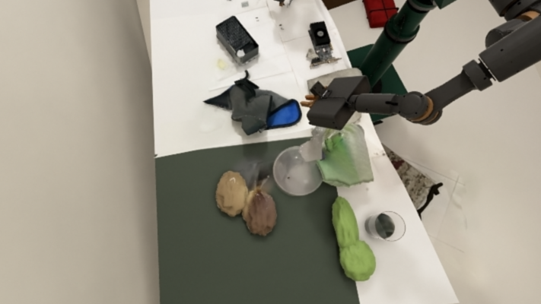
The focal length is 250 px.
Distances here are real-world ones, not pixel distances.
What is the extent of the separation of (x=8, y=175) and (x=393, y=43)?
1411mm

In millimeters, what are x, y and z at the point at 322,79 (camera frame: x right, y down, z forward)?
(176, -248, 942)

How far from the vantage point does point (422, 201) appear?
1.660 meters

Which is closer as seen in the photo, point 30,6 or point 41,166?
point 41,166

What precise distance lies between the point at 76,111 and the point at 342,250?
0.875 metres

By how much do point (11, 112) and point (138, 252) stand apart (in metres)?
0.533

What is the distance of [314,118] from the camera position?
63.7 cm

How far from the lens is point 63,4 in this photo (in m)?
0.817

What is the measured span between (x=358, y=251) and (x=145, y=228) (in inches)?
30.06

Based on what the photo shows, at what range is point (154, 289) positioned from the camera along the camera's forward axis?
809 millimetres

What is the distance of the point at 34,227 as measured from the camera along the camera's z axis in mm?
419

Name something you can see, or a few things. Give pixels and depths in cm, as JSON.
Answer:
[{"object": "greens", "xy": [358, 261], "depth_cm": 69.9}, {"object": "wrinkled lumps", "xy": [256, 213], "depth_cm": 74.3}, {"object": "translucent round container", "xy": [296, 166], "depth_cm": 77.9}, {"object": "black rectangular case", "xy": [233, 27], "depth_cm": 95.9}, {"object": "drinking glass", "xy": [382, 224], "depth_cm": 76.5}]

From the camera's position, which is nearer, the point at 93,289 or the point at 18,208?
the point at 18,208

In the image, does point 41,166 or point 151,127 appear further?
point 151,127

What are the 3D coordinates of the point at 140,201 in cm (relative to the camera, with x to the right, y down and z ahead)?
(-52.4, 20.3, 92.6)

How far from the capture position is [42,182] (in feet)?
1.559

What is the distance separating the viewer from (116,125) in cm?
92.2

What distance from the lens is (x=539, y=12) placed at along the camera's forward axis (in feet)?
2.159
